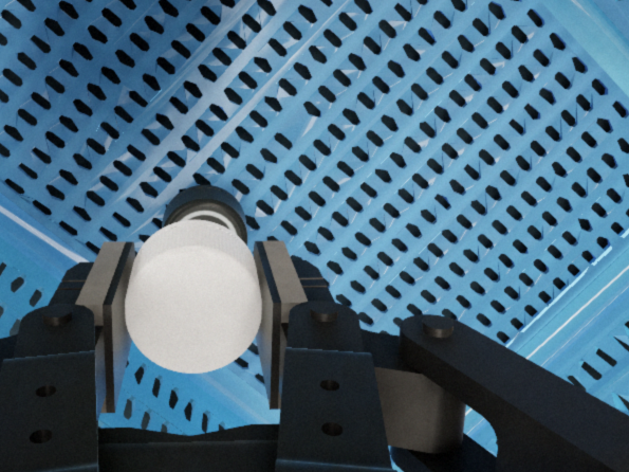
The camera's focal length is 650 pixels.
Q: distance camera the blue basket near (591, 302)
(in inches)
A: 10.7 inches.
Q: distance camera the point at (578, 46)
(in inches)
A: 9.3 inches.
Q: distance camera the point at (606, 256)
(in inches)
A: 10.5 inches.
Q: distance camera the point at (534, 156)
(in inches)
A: 9.8 inches.
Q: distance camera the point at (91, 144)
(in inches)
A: 8.8 inches.
